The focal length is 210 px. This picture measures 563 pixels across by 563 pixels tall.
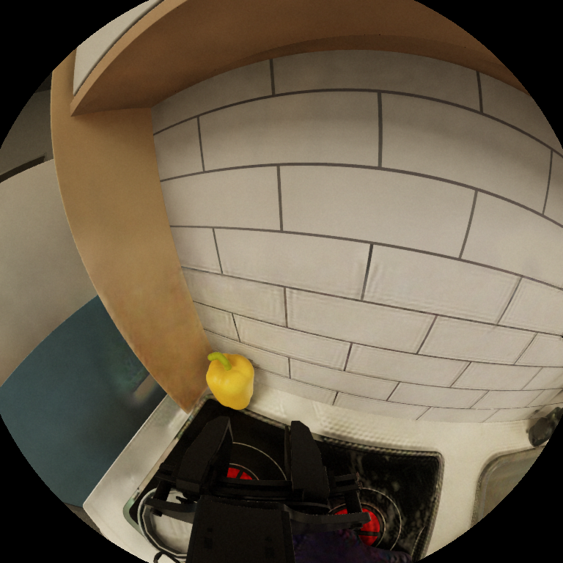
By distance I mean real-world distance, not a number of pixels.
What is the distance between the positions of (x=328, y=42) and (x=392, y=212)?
85 mm

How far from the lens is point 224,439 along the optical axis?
8.9 centimetres

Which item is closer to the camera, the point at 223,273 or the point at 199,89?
the point at 199,89

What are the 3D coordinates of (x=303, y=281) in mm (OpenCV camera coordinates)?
(13, 0, 131)

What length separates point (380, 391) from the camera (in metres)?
0.160

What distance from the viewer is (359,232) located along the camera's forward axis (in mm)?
100

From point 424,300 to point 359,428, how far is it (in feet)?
0.519

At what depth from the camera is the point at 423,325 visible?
11.2cm

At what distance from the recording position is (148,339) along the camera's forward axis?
0.476 ft

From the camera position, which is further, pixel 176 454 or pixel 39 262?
pixel 39 262

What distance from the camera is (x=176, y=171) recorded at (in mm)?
121

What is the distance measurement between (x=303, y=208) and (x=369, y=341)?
0.319 feet

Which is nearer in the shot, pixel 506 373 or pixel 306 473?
pixel 306 473

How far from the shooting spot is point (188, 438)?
167 mm

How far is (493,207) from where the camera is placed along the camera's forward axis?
0.203 ft

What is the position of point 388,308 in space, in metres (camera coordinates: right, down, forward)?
(0.064, 0.016, 0.116)

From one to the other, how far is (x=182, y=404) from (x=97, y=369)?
0.591ft
